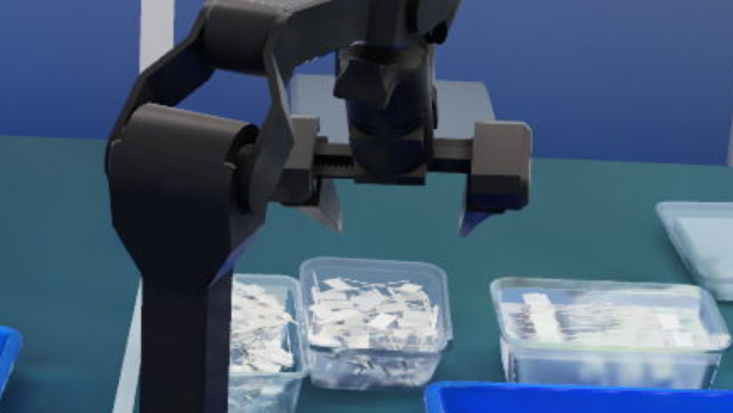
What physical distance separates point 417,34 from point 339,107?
6.491 ft

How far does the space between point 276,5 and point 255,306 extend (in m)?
0.575

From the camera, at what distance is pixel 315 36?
1162 mm

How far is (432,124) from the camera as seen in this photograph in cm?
138.9

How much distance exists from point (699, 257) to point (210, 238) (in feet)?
3.042

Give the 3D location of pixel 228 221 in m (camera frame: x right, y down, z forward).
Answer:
(-0.070, 0.008, 1.058)

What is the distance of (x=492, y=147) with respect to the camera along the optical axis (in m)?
1.407

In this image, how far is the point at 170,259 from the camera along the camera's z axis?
1.083m

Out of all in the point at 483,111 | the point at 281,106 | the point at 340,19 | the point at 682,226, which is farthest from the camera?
the point at 483,111

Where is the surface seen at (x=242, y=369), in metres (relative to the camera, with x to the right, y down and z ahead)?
(-0.093, 0.122, 1.558)

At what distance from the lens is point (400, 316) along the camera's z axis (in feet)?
5.728

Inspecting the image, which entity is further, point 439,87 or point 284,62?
point 439,87

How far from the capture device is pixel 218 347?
1.118 m

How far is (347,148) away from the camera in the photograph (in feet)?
4.665

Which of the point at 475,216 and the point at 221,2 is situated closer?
the point at 221,2

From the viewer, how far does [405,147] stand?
1365 mm

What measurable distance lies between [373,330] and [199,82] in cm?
59.1

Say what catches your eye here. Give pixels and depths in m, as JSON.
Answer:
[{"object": "translucent plastic tray", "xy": [713, 248], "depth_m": 1.924}]
